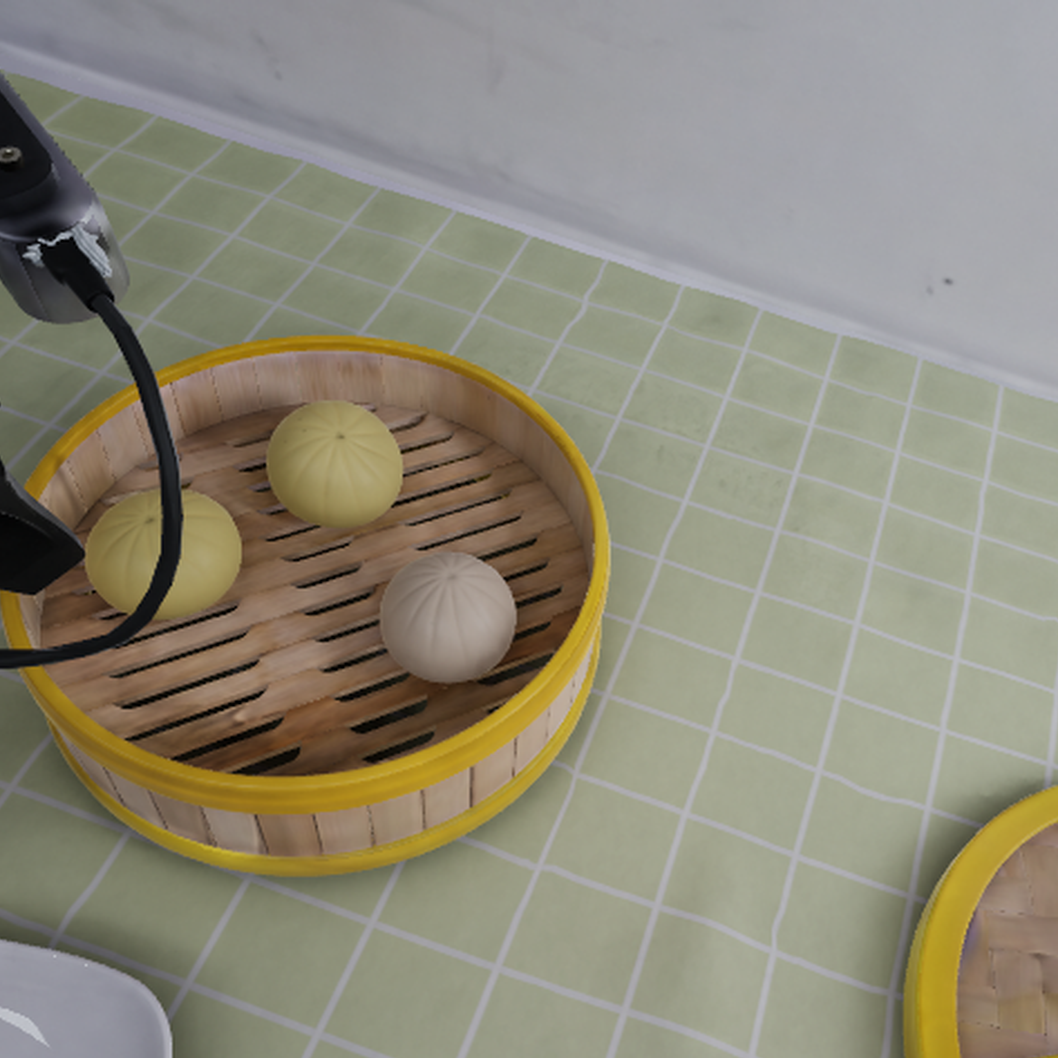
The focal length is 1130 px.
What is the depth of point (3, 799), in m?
0.410
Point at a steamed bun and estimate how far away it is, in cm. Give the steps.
Position in the image: (475, 627)
Edges: (380, 617), (516, 617)
Size in pixels = 516 - 380 = 136 px
Real size ~ 5.0 cm
Distance = focal length * real size / size in pixels = 1130 * 5.0 / 136 = 41.5 cm
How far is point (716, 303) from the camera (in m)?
0.643
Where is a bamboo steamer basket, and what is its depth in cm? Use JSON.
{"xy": [242, 815], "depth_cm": 37.2}
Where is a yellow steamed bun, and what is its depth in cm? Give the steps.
Position in the image: (327, 466)
Edges: (266, 464), (402, 464)
Size in pixels = 402 - 266 = 136 px
Real size ~ 5.3 cm
Distance = focal length * real size / size in pixels = 1130 * 5.3 / 136 = 44.0 cm
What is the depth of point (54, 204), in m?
0.244
